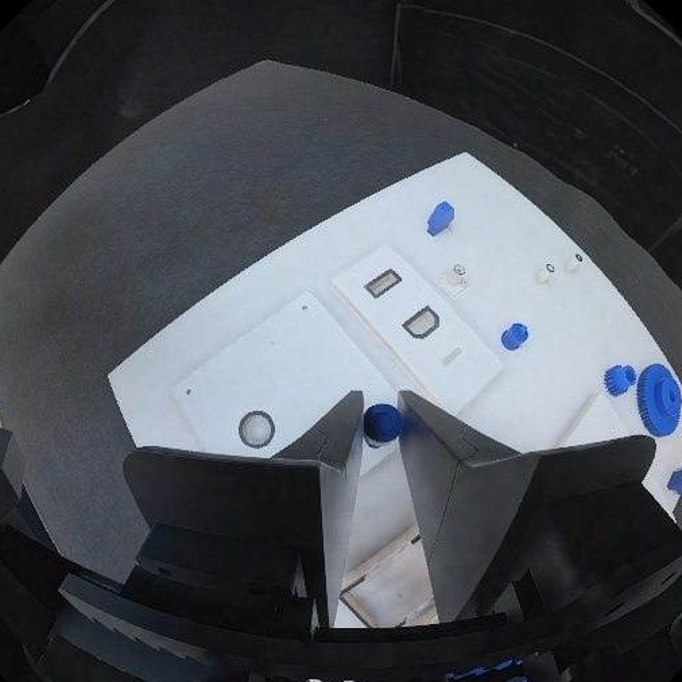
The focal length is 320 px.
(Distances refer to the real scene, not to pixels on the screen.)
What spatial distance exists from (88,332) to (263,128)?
283 mm

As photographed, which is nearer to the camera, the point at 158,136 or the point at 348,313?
the point at 348,313

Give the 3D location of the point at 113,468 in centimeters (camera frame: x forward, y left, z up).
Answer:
(17.7, 16.2, -8.9)

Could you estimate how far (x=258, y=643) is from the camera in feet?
0.070

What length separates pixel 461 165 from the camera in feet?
0.875

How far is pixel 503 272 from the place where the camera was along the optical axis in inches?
8.62

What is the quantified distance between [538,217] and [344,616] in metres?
0.343

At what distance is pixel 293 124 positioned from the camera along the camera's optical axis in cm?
30.8

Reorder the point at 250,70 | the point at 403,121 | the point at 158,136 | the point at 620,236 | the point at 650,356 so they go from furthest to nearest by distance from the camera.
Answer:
the point at 250,70 → the point at 158,136 → the point at 403,121 → the point at 620,236 → the point at 650,356

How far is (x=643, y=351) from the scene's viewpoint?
193 mm

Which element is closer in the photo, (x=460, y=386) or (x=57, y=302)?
(x=460, y=386)

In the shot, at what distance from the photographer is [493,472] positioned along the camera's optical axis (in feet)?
0.140

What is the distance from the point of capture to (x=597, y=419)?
162 mm

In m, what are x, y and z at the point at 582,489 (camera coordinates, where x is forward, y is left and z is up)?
(0.034, -0.036, -0.022)

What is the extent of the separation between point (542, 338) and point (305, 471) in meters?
0.222

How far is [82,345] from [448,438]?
0.936 feet

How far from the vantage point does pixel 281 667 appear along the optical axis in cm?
2.0
